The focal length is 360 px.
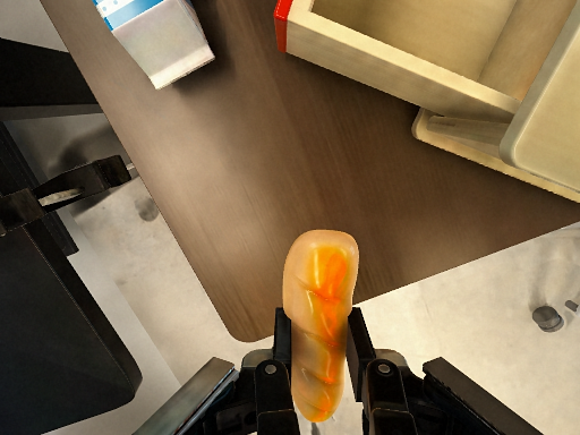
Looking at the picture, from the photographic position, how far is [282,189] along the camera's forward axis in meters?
0.24

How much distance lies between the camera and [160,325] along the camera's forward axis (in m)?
1.11

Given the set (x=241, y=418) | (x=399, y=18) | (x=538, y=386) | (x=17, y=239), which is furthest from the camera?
(x=538, y=386)

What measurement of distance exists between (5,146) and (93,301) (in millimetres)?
711

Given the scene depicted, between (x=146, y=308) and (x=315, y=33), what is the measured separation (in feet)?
3.67

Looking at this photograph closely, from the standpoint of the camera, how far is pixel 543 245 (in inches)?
40.37

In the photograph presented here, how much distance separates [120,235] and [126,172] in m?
0.80

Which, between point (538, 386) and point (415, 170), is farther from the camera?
point (538, 386)

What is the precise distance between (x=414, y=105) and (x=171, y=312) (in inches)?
41.00

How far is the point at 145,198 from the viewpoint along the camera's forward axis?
0.98 metres

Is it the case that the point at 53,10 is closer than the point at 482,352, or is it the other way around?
the point at 53,10

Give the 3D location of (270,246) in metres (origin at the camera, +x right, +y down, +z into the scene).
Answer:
(-0.014, 0.021, 0.254)

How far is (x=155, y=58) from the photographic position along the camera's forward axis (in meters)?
0.19

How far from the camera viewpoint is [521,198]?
0.25m

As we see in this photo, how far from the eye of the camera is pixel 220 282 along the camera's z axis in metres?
0.26

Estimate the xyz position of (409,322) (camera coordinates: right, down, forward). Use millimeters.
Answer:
(371, 326, 1108)

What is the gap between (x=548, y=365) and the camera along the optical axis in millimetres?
1160
